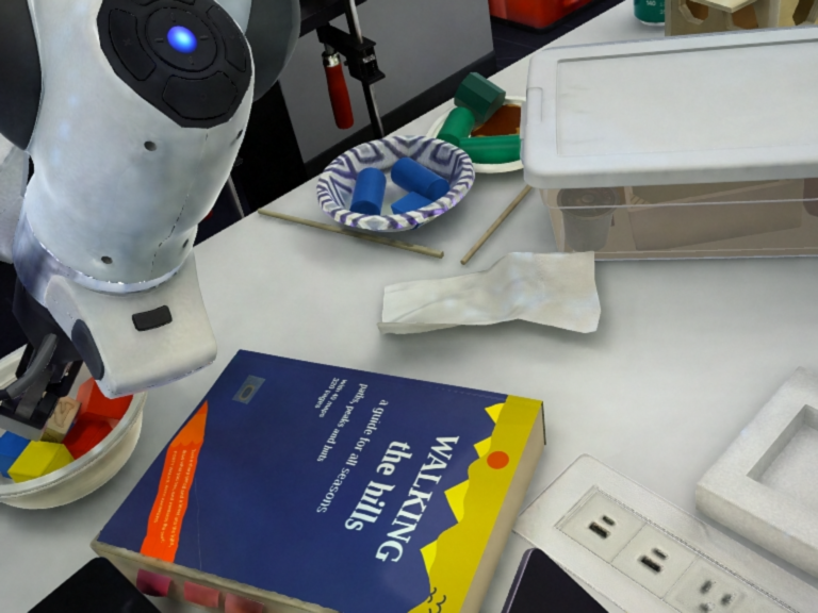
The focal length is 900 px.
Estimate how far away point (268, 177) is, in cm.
104.5
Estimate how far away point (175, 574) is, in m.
0.545
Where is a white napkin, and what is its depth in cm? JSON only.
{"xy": [484, 296], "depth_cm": 73.5}
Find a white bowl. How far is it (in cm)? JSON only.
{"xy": [65, 482], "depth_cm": 61.6}
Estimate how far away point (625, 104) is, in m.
0.707
